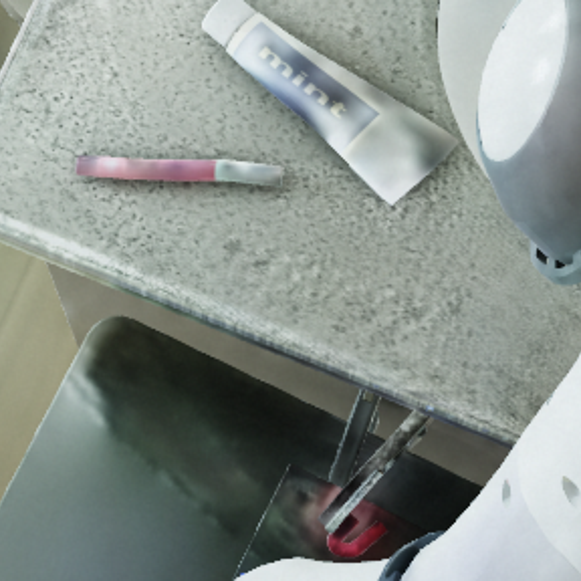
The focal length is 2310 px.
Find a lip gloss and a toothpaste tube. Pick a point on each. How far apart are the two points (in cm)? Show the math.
Lip gloss: at (85, 168), depth ~ 136.8 cm
Toothpaste tube: at (339, 101), depth ~ 136.3 cm
Difference in the image plane ~ 15.5 cm
Depth difference = 136.8 - 136.3 = 0.5 cm
Total distance = sqrt(difference in the image plane**2 + depth difference**2) = sqrt(15.5**2 + 0.5**2) = 15.5 cm
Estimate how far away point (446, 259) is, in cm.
135.3
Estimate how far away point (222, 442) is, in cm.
144.4
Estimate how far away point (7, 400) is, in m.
2.26
